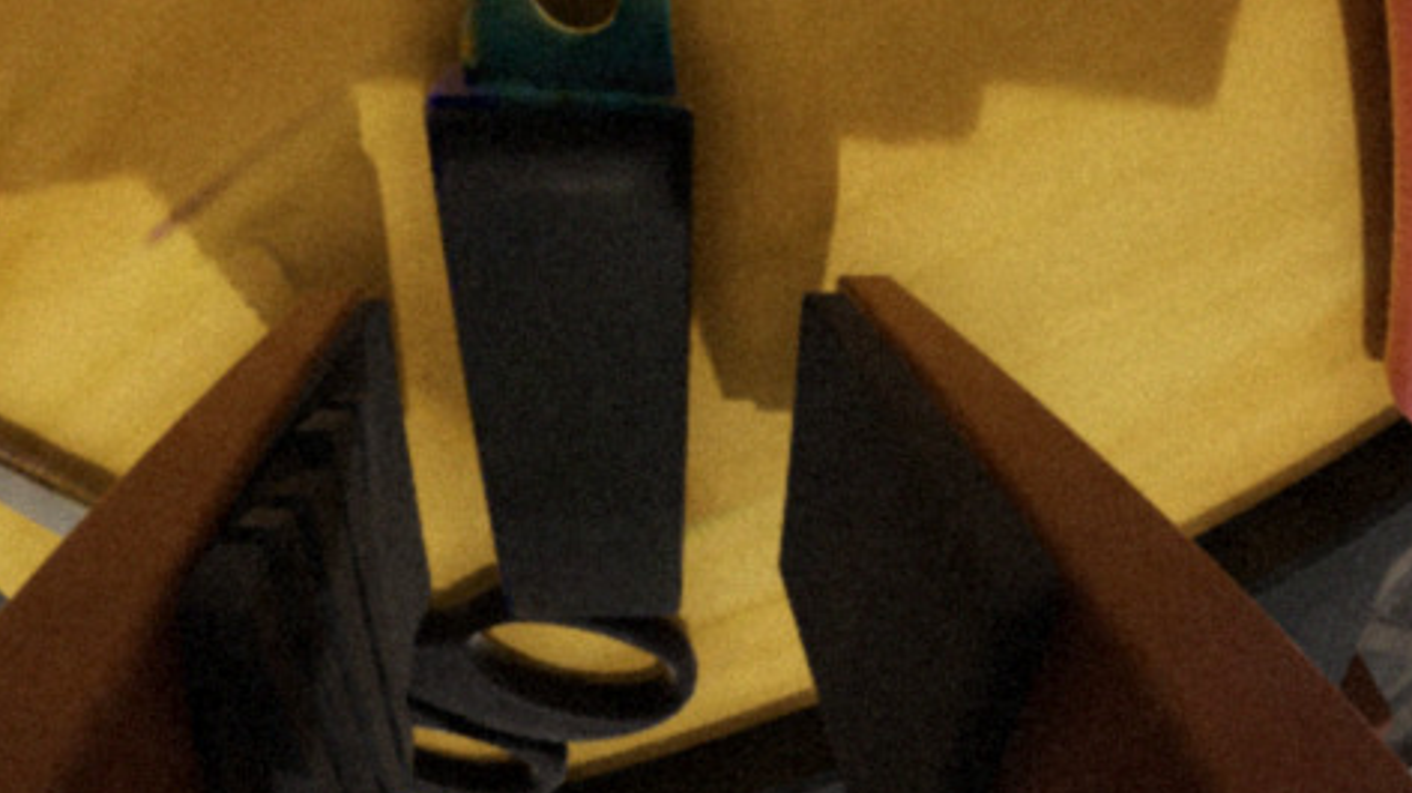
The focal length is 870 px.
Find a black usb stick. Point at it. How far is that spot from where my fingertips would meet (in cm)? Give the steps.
Where the fingertips would meet: at (605, 445), depth: about 6.8 cm
Black usb stick: at (596, 357), depth: about 6.8 cm
Forward = object depth - fingertip depth = 6.8 - 6.8 = 0.0 cm
Right of the fingertips: about -0.1 cm
Down from the fingertips: about -0.7 cm
Straight-line distance = sqrt(forward^2 + right^2 + down^2) = sqrt(0.0^2 + (-0.1)^2 + (-0.7)^2) = 0.7 cm
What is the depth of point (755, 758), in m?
0.114
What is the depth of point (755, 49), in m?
0.062
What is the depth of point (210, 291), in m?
0.073
